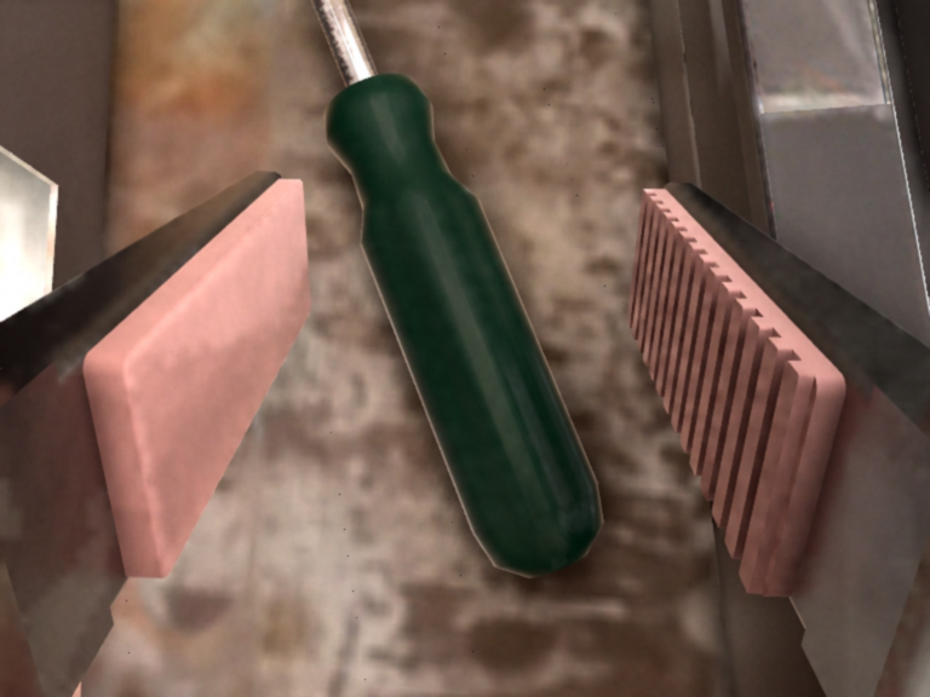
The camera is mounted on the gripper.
side-to-side offset of the spot at (137, 75) from fingertips
Give it in cm. Use a full sentence. Answer: Centering the tool tip on the spot at (137, 75) calls for a sideways translation of 6.3 cm to the left.
Horizontal and vertical move so the jaws point at the spot at (265, 115) in cm? Use a full sentence. Answer: The end effector points straight at the spot at (265, 115) after shifting 3.9 cm to the left and 1.2 cm up.
How big a vertical shift, in the tool frame, aims the gripper at the spot at (609, 362) in cm? Use a full sentence. Answer: From the hand camera's perspective, the spot at (609, 362) is offset from the gripper centerline by 2.6 cm down.
quick one: wrist camera frame, up or down for the fingers to point at the spot at (137, 75)
Use a full sentence. Answer: For the jaws to point directly at the spot at (137, 75), the camera frame direction is up.
The spot at (609, 362) sits on which side of the fingers, left or right? Use a full sentence. Answer: Relative to the gripper, the spot at (609, 362) is on the right.
The spot at (137, 75) — how far ahead of the fingertips along the approach axis in cm? Use a full sentence. Answer: The along-axis distance from the fingertips to the spot at (137, 75) works out to 4.7 cm.
